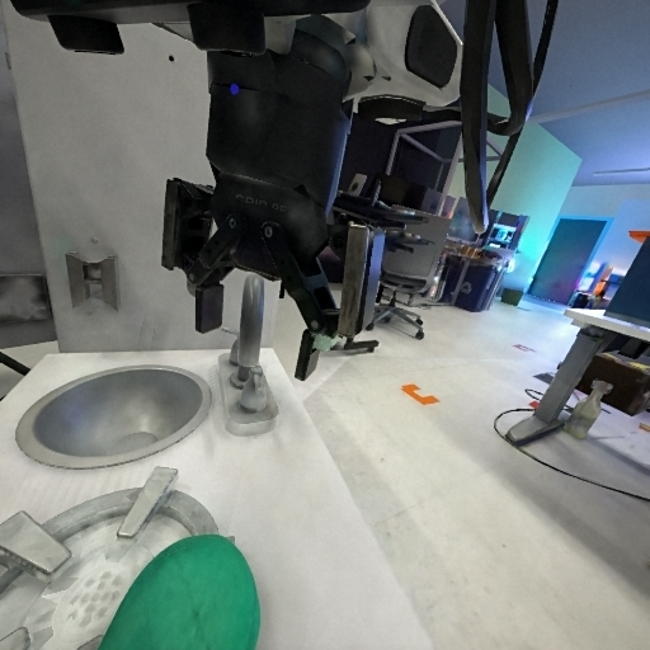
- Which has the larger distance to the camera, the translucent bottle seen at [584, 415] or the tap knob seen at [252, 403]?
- The translucent bottle.
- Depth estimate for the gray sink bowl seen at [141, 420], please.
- 34 centimeters.
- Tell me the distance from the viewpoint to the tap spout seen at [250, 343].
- 23 centimeters.
